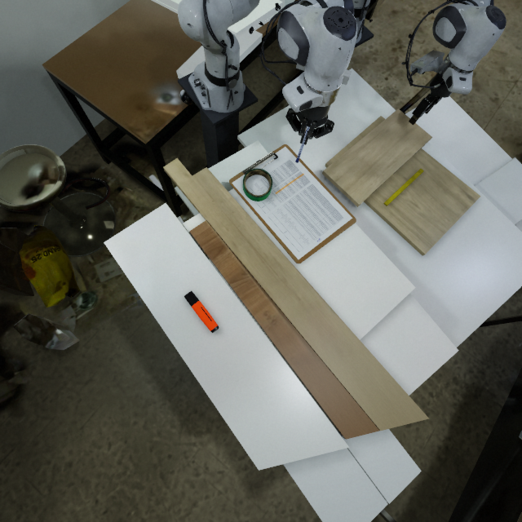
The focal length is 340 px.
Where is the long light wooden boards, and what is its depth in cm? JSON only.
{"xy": [320, 320], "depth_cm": 86.9}
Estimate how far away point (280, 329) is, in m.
0.856
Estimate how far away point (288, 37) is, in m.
0.698
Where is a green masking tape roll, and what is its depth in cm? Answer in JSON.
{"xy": [261, 171], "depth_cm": 98.3}
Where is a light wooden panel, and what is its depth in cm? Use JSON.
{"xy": [395, 146], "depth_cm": 120.7}
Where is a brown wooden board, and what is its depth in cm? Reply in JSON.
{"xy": [347, 418], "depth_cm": 80.3}
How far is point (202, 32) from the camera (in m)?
0.901
